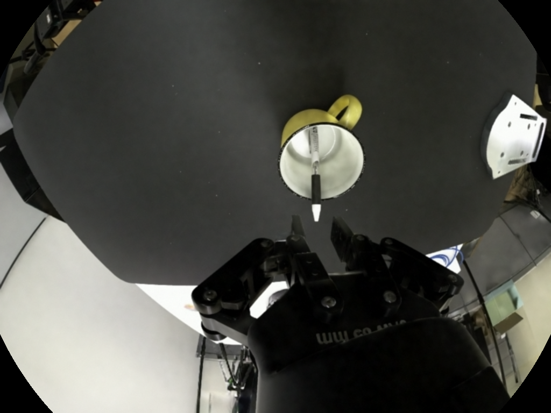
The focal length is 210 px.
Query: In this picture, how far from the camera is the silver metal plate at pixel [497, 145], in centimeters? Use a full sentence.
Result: The distance between the lens and the silver metal plate at pixel [497, 145] is 22.8 centimeters.
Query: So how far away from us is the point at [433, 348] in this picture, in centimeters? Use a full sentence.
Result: The depth of the point at [433, 348] is 2.7 centimeters.
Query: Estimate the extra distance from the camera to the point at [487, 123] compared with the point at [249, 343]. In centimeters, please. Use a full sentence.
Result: In this image, the point at [487, 123] is behind the point at [249, 343] by roughly 15.8 centimeters.
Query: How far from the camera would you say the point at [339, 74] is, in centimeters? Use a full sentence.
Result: From where the picture was taken, the point at [339, 74] is about 22.2 centimeters away.
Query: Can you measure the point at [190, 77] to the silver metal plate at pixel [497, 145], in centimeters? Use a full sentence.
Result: The vector from the point at [190, 77] to the silver metal plate at pixel [497, 145] has a length of 55.0 centimeters.
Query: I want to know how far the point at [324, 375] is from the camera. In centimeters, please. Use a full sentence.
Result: From where the picture was taken, the point at [324, 375] is about 3.2 centimeters away.
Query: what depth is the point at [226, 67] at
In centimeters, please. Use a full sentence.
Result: The point at [226, 67] appears at a camera distance of 22.0 centimeters.
